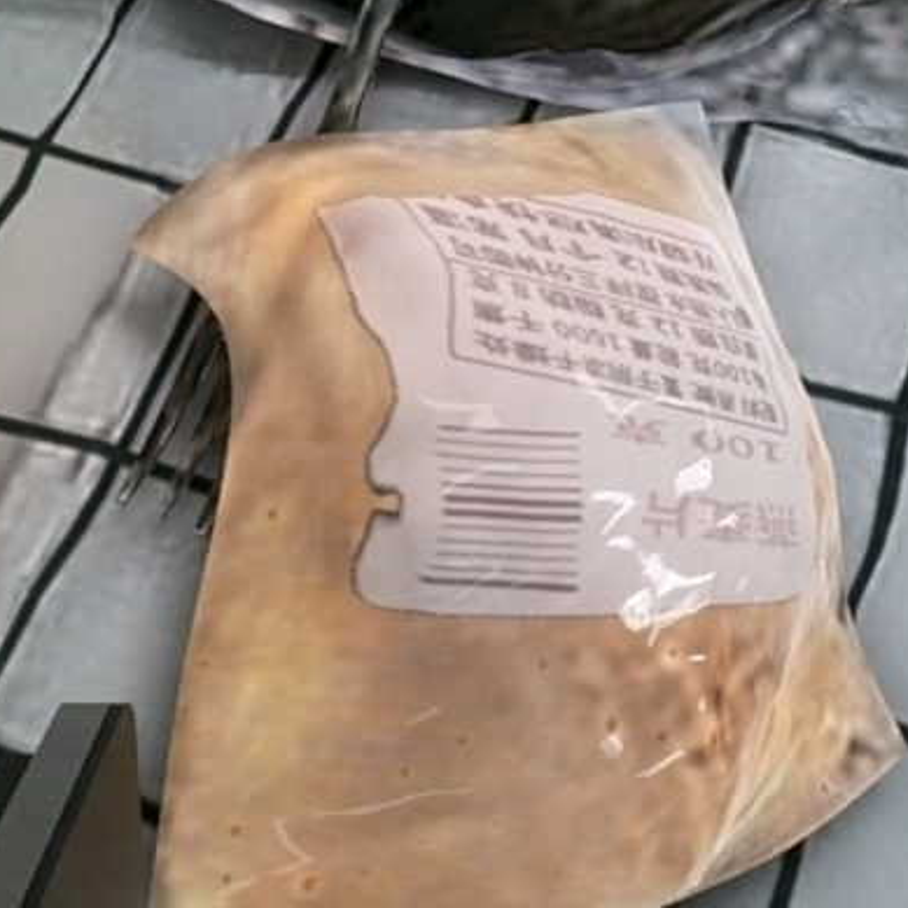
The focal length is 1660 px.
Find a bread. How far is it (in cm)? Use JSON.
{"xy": [432, 376], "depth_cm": 20.5}
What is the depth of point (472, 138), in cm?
25.7
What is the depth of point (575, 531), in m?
0.19
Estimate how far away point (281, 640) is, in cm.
20.5
